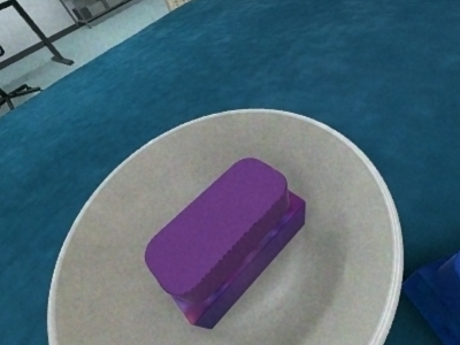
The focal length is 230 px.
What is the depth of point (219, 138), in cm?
12.6
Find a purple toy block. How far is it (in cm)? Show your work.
Position in the image: (214, 237)
Endpoints: (170, 295), (286, 179)
Apparent size = √((286 − 170)² + (295 − 179)²) = 164 px
True size ≈ 5.4 cm
Distance from the camera = focal length × true size / apparent size = 230 × 5.4 / 164 = 7.6 cm
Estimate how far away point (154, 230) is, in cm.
12.2
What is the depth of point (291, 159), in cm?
11.7
